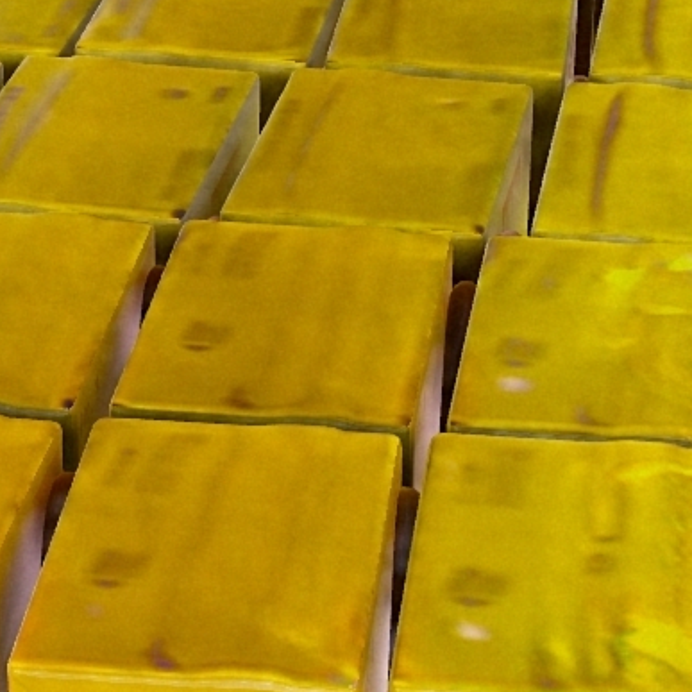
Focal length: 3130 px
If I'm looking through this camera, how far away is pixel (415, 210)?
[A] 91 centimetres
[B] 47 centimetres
B

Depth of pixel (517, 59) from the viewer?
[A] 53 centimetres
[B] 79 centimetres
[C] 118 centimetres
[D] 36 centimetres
A

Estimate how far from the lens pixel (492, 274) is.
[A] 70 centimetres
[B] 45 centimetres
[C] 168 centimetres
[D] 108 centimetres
B

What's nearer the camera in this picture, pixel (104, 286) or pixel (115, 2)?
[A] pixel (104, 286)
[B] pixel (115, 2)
A

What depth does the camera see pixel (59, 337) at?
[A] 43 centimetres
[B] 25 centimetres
A

